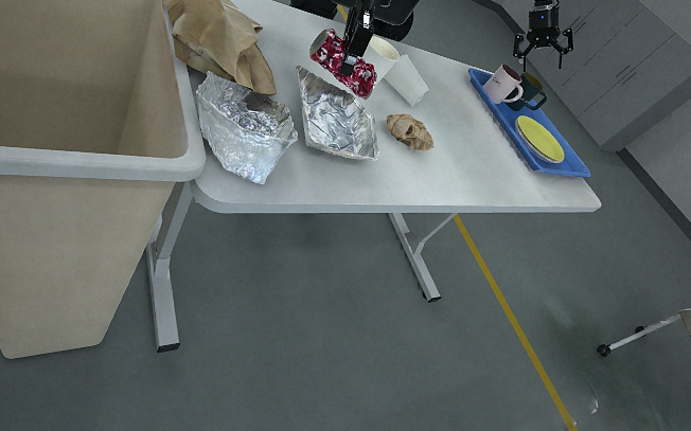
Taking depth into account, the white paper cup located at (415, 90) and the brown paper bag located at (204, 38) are 50.3cm apart.
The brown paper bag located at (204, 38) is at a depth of 65.3cm.
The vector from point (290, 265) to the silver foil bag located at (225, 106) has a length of 90.4cm.
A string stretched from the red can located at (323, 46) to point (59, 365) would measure 96.3cm.
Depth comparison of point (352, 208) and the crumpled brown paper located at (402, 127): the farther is the crumpled brown paper located at (402, 127).
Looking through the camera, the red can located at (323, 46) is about 67.7cm away.
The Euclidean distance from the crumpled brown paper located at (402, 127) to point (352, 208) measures 23.4cm.
